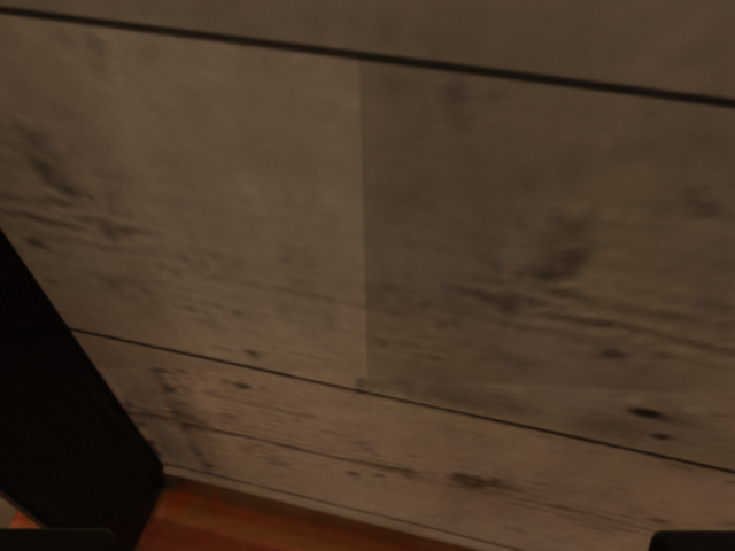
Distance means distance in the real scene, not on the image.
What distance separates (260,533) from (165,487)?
0.049m

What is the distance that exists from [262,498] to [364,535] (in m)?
0.048

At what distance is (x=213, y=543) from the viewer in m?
0.269

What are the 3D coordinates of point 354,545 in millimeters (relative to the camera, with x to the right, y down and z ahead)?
(-6, 114, 268)

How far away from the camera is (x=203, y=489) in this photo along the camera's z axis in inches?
11.16

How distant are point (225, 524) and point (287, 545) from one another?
0.029 meters

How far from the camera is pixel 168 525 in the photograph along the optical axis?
27.4 cm

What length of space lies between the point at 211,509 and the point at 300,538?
0.042 meters

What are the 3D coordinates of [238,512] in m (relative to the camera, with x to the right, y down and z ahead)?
(-0.056, 0.104, 0.277)

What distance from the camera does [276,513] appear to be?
0.908 ft

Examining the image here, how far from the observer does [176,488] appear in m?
0.284

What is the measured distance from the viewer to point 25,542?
0.047 m

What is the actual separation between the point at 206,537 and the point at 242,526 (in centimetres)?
1.6

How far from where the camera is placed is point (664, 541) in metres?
0.047

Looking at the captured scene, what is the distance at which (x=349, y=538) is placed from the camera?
0.885 ft

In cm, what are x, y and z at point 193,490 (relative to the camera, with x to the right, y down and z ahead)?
(-7.8, 9.6, 28.3)

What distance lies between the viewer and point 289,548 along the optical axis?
268 mm
